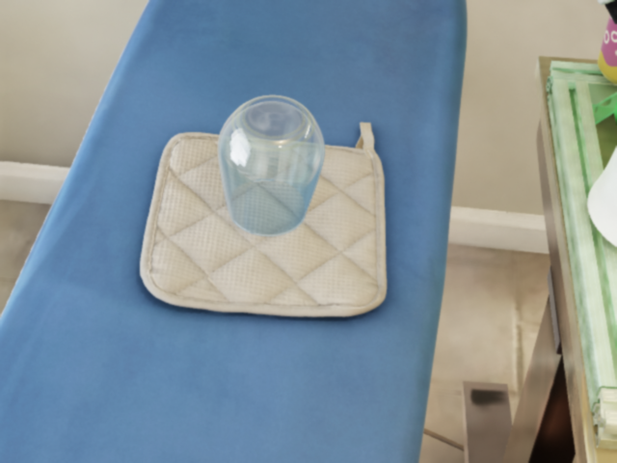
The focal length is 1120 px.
Question: Let me know the depth of the clear glass cup at pixel x=263, y=129. Answer in meters.
Answer: Somewhere near 0.90 m.

Question: How far off is the quilted pot holder at pixel x=216, y=276 from whoever took this picture (meters)?
Answer: About 0.93 m.

Question: depth check: the spot at x=515, y=439 vs the spot at x=483, y=120, which is farther
Answer: The spot at x=483, y=120, by depth.

